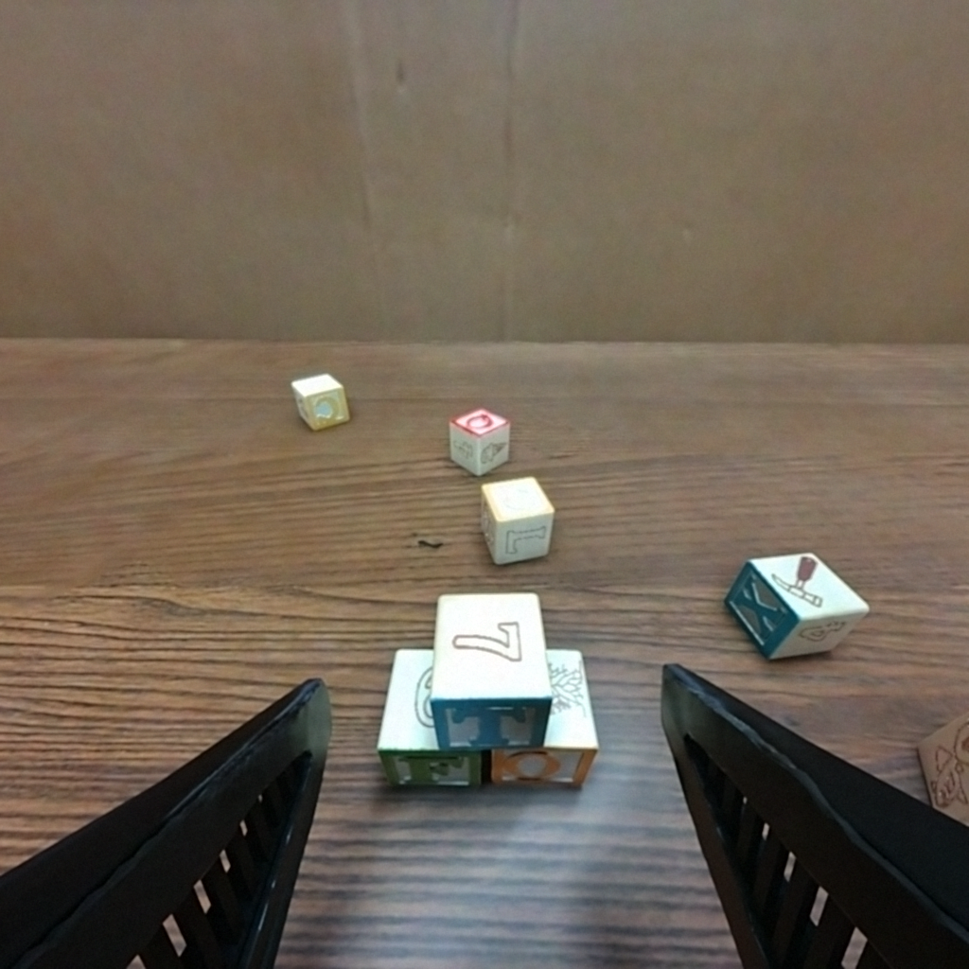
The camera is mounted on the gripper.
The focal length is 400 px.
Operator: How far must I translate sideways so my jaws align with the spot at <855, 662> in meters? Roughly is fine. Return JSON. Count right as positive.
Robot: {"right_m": 0.15}
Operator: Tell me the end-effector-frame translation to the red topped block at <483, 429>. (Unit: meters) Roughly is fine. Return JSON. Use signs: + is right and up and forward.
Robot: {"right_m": 0.00, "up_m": 0.03, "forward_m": 0.18}
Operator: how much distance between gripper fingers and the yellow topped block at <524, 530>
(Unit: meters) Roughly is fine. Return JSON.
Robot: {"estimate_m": 0.11}
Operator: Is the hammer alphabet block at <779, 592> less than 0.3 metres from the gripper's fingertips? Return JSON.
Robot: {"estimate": true}
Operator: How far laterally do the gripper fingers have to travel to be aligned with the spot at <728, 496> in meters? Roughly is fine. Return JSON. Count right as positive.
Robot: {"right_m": 0.15}
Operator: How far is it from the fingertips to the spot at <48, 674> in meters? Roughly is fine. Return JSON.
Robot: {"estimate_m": 0.19}
